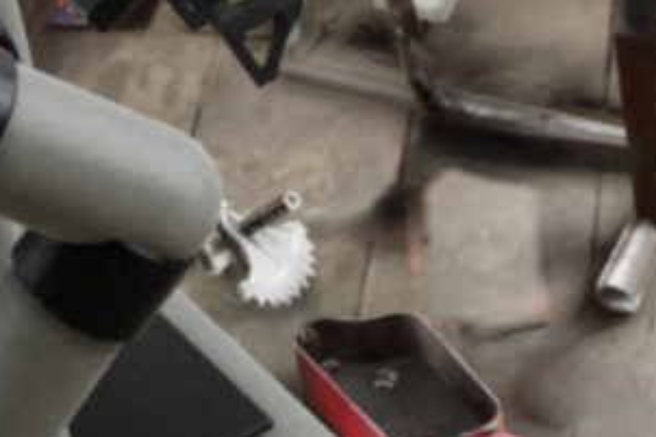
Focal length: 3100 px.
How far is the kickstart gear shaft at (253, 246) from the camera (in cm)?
237.4
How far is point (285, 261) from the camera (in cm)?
242.8
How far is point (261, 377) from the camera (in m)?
2.082
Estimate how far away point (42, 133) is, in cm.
168.2
